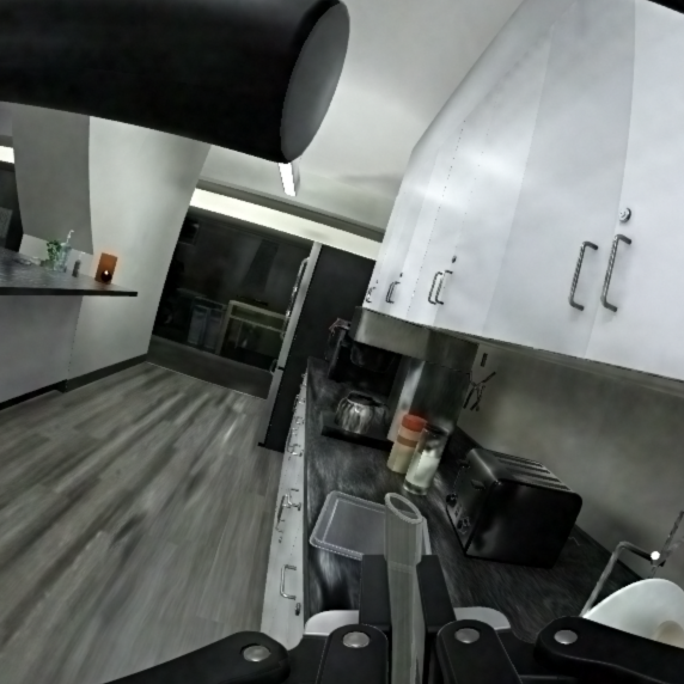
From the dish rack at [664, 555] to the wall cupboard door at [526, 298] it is 26.5 inches.
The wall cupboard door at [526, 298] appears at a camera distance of 30.0 inches.
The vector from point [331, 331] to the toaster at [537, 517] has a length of 37.9 inches.
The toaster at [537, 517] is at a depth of 29.6 inches.
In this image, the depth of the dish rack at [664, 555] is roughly 5.9 inches.
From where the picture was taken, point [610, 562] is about 6.9 inches away.
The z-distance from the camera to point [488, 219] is 42.6 inches.
